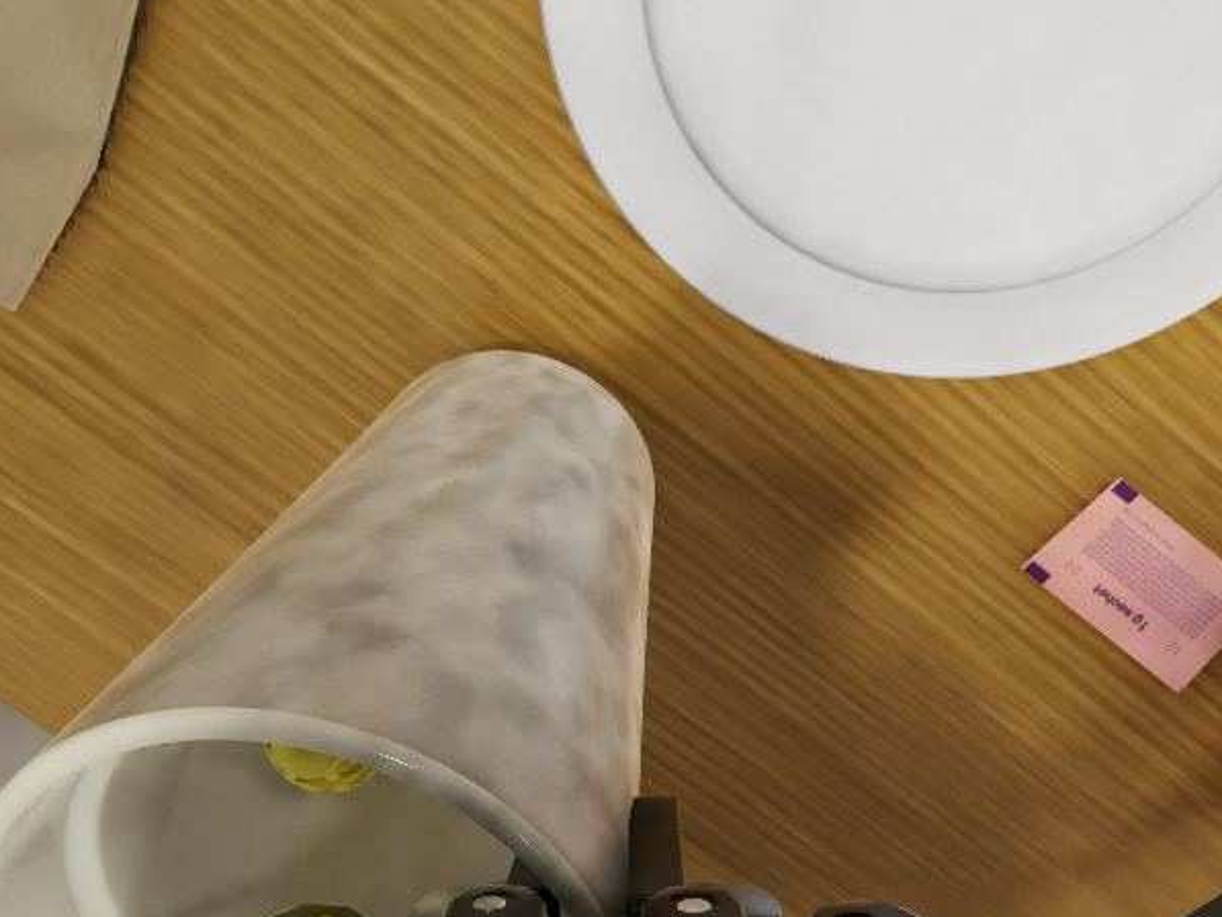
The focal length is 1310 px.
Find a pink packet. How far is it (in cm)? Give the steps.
Pixel: (1116, 547)
Edges: (1103, 634), (1186, 530)
Size in pixels = sqrt((1186 - 1103)**2 + (634 - 530)**2) = 133 px
Physical size ~ 3.5 cm
Distance = focal length * physical size / size in pixels = 1310 * 3.5 / 133 = 34.5 cm
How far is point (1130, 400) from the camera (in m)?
0.32
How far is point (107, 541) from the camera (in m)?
0.37
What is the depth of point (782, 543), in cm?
34.6
